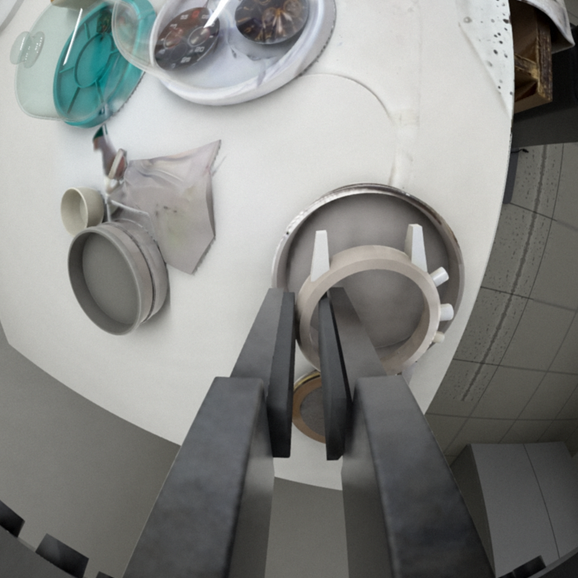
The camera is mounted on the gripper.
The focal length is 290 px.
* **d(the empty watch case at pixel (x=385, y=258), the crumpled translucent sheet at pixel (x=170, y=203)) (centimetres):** 11
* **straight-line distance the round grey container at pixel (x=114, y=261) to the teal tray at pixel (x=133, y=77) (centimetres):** 11
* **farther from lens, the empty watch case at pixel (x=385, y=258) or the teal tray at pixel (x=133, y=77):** teal tray
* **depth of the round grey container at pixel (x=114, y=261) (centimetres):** 15
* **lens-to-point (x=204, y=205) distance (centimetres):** 13
